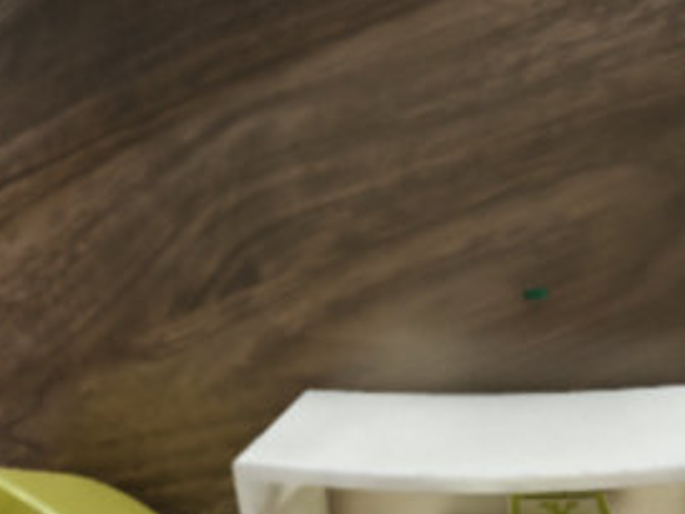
### Assess if pixel (11, 285) is at a larger distance from the camera than pixel (336, 205).
A: Yes
B: No
A

### how far away is pixel (532, 376) from the camera in this shot
A: 4.2 inches
B: 2.3 inches
C: 7.7 inches
C

### I'd like to know the distance between pixel (532, 376) and pixel (482, 16).
A: 4.5 inches
B: 8.2 inches
A

### Does the gap between the lens and pixel (1, 462) exceed 5.3 inches?
A: Yes
B: No
A

### How far does pixel (11, 285) sit from pixel (462, 187)?
A: 13.0 inches
B: 7.3 inches
C: 22.9 inches
B

### What is the depth value of pixel (462, 187)?
A: 12.8 inches
B: 7.7 inches
C: 4.6 inches
B

### Seen from the camera, which is farther off, pixel (248, 298) or pixel (482, 16)?
A: pixel (248, 298)
B: pixel (482, 16)
A

### Please compute the straight-line distance between pixel (336, 205) and pixel (248, 298).
A: 6.8 inches
B: 1.7 inches
C: 2.7 inches
D: 4.3 inches
B

